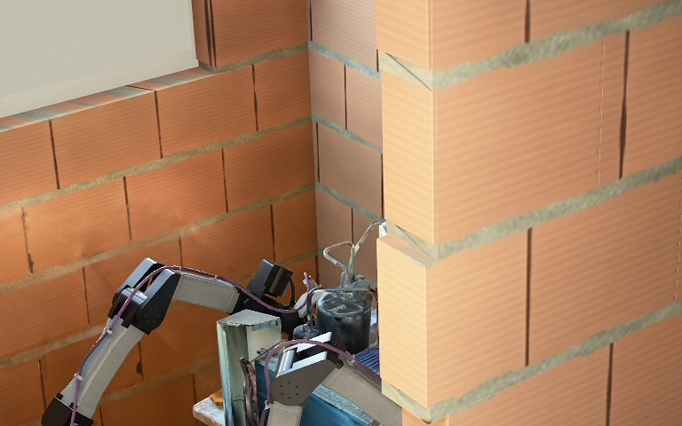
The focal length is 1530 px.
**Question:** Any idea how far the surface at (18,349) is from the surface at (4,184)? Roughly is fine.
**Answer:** Just about 45 cm.

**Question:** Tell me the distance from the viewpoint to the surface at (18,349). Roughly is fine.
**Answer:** Looks like 392 cm.

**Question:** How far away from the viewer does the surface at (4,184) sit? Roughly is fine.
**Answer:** It's 374 cm away.

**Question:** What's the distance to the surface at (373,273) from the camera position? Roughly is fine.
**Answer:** 420 cm from the camera.

